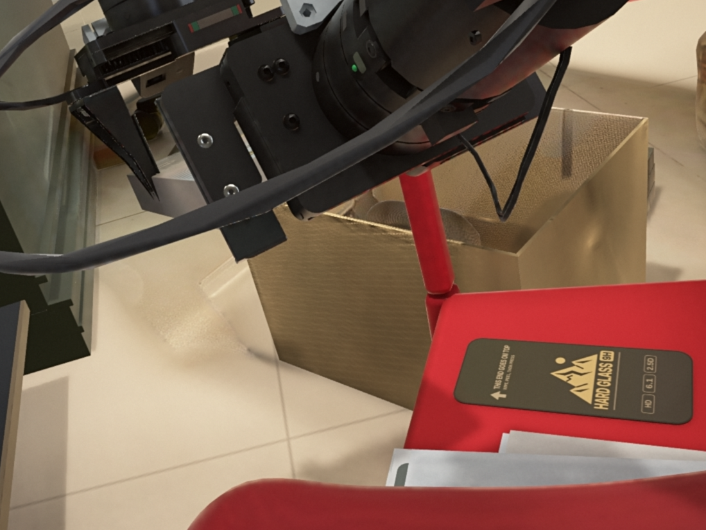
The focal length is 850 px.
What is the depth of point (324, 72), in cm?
28.0
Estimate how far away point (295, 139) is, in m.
0.287
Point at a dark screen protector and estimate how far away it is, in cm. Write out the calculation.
Location: (592, 371)
Opposite edges: (460, 366), (693, 389)
Span in the image = √((693 − 460)² + (389 − 366)²) = 234 px
Actual span ≈ 14.7 cm
Distance = focal length × actual span ÷ span in the image = 850 × 14.7 ÷ 234 = 53.4 cm
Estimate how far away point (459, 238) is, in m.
1.059
